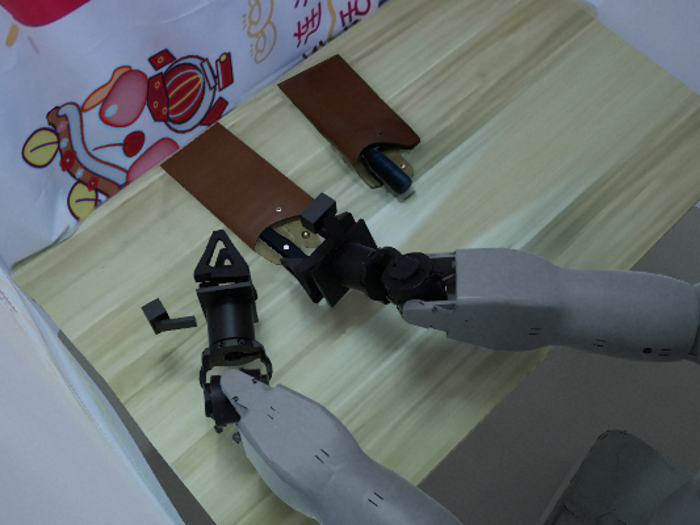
The 3D distance between the brown leather blade guard @ (218,187) and point (223,353) comes to 316 mm.
The 3D distance between point (216,202) and the cleaver @ (281,247) comes to 126 mm.
The 3D distance between point (604,482) and point (285,419) comes to 824 mm.
The 3D distance between point (343,106) and point (225,130) comes to 187 mm.
The cleaver @ (281,247) sits 1135 mm from the camera.
The camera sees point (604,482) at a depth of 1466 mm.
For point (285,419) versus the brown leather blade guard @ (218,187), the deeper object is the brown leather blade guard @ (218,187).
